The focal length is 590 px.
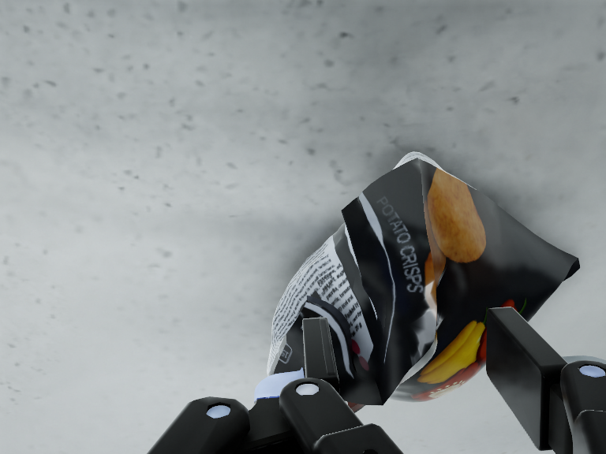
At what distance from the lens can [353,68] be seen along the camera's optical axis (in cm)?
19.3

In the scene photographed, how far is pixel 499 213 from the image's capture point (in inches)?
9.19

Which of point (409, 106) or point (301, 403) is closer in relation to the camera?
point (301, 403)

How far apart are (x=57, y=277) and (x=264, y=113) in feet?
0.37

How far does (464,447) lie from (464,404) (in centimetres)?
5.1

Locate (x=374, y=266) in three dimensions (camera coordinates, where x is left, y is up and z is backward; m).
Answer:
(-0.021, -0.011, -0.170)

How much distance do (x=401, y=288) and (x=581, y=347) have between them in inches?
7.39

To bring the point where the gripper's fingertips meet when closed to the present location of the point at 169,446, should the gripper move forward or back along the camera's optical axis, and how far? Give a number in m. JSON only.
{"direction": "back", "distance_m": 0.066}

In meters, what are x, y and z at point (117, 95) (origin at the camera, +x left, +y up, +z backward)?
(0.060, 0.043, -0.190)

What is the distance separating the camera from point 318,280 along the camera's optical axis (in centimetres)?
22.1

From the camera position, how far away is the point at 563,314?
0.29 meters

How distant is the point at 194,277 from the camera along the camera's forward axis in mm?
248

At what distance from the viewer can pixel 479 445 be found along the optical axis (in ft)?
1.22

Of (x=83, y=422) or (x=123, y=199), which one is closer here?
(x=123, y=199)

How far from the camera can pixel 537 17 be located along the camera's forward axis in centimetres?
18.8

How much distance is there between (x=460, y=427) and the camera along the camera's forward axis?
355 millimetres

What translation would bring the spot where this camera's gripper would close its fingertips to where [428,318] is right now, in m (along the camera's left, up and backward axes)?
(-0.008, 0.006, -0.006)

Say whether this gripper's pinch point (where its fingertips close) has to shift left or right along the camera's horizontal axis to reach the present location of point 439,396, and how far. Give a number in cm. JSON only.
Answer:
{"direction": "right", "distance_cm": 2.5}

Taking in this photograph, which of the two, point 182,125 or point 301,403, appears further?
point 182,125

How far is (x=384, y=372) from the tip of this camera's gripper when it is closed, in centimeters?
2.0

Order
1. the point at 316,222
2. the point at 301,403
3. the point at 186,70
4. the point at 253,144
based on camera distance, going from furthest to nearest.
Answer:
the point at 316,222, the point at 253,144, the point at 186,70, the point at 301,403

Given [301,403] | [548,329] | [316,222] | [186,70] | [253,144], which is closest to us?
[301,403]

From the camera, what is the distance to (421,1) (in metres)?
0.18

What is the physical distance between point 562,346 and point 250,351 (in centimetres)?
16.5

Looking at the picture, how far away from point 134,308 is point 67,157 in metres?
0.08

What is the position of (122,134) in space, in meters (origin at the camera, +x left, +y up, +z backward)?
(0.062, 0.032, -0.200)

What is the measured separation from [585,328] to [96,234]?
0.24 metres
